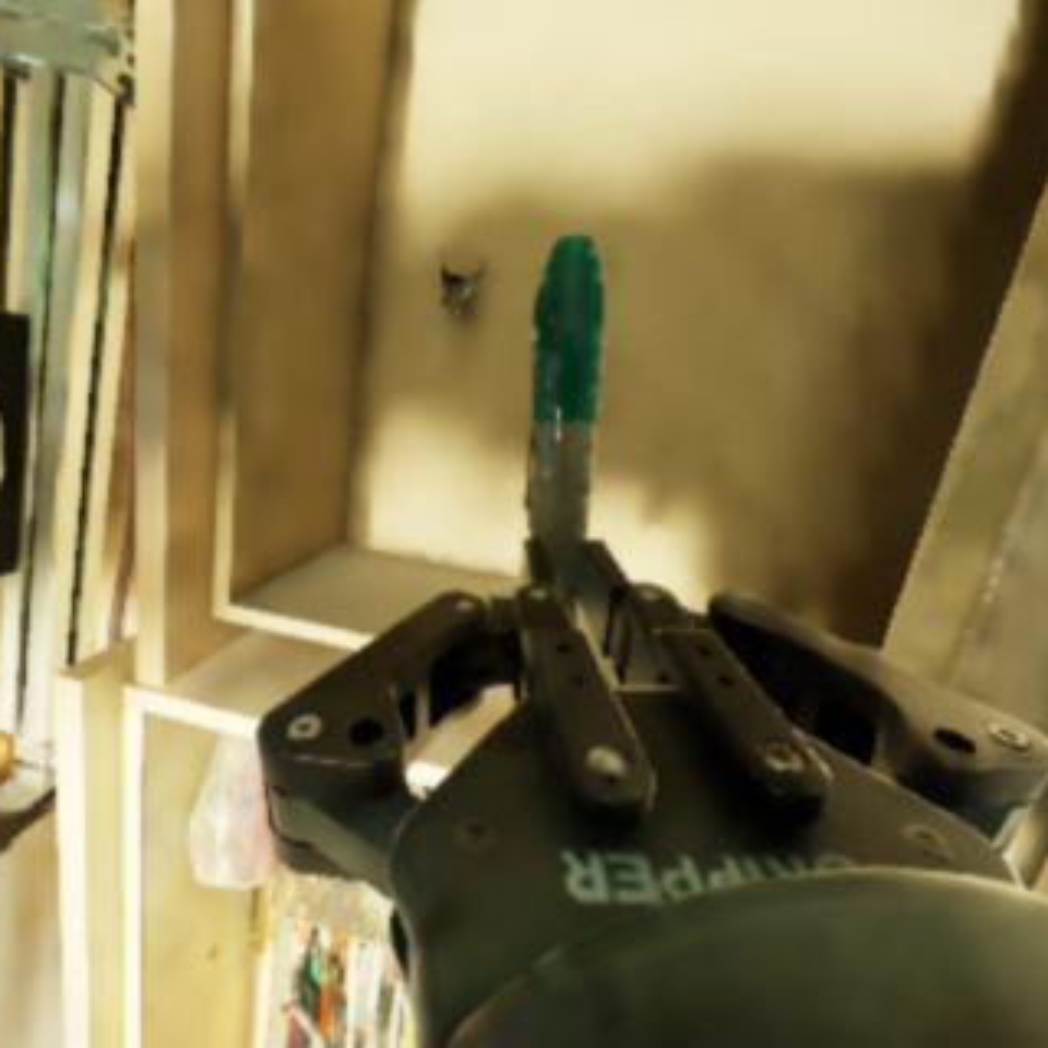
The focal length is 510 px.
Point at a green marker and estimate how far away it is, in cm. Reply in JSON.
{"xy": [558, 397], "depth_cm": 15.1}
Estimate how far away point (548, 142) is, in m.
0.342
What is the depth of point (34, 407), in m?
0.330
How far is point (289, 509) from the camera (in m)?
0.328
